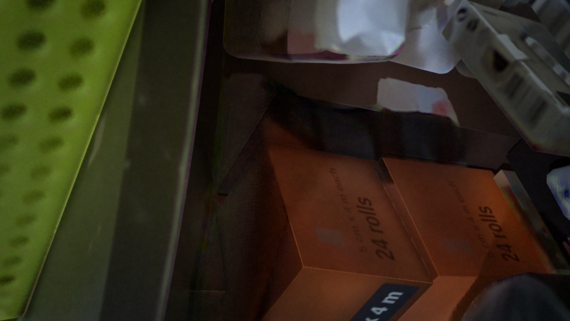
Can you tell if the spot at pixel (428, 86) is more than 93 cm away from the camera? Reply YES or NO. NO.
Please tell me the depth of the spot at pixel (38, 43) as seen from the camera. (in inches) The spot at pixel (38, 43) sits about 7.9 in away.
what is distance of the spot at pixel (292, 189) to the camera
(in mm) I'd say 347 mm.
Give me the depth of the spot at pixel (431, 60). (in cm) Approximately 35.2 cm.
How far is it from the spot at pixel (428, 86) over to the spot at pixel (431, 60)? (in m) Best guess: 0.064 m.
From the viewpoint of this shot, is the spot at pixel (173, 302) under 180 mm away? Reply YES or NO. NO.
